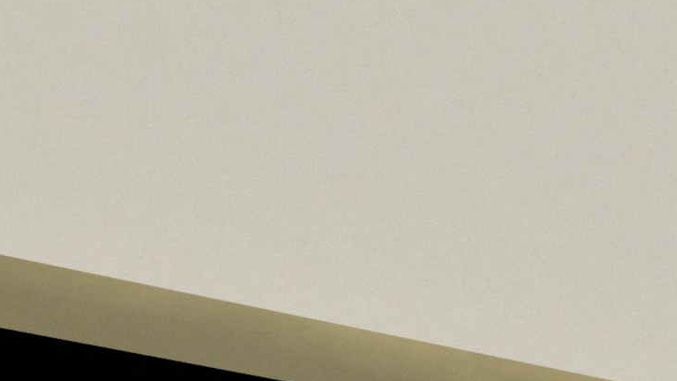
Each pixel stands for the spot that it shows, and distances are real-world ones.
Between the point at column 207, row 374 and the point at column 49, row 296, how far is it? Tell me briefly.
Roughly 13.6 centimeters.

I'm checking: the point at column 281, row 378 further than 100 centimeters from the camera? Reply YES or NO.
NO

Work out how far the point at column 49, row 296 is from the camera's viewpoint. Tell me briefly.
Close to 74.1 centimeters.

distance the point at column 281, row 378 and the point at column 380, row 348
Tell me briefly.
Somewhere around 10.0 centimeters.

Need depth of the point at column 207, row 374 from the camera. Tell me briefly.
Depth: 74.4 centimeters.

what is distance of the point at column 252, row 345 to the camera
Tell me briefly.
Looks like 76.9 centimeters.

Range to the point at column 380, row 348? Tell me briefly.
Estimated at 81.1 centimeters.

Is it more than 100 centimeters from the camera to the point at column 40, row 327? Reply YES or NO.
NO

